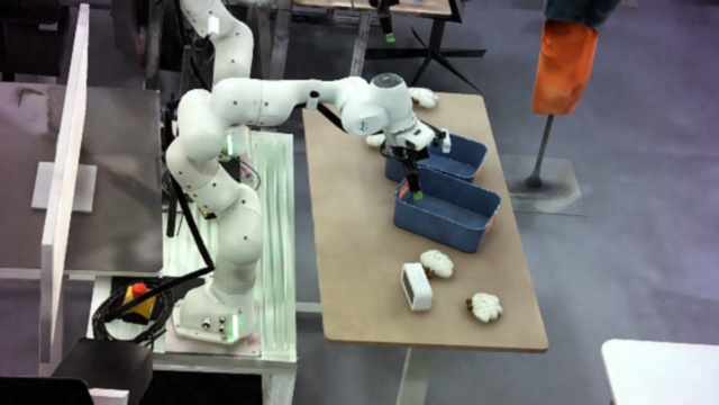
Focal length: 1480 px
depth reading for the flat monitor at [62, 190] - 11.9 ft
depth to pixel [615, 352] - 13.0 ft
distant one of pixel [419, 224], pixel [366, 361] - pixel [366, 361]
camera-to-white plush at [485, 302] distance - 13.1 ft
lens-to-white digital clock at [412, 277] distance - 13.0 ft
